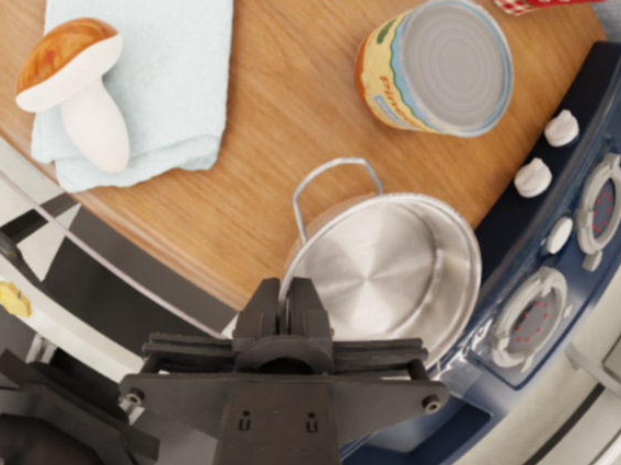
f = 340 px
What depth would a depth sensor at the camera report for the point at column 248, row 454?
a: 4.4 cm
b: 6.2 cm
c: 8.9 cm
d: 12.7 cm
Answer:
b
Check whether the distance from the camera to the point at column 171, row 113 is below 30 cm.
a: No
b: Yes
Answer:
b
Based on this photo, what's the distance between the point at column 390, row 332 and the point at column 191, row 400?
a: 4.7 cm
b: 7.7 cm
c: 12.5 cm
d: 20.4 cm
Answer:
c
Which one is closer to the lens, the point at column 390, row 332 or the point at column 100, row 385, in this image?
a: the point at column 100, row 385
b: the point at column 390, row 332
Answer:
b
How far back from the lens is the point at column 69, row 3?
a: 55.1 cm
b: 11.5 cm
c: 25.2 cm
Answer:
b
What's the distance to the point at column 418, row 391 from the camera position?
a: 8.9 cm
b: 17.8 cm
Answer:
a
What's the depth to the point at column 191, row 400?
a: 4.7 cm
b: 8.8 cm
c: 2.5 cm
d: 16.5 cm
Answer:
b
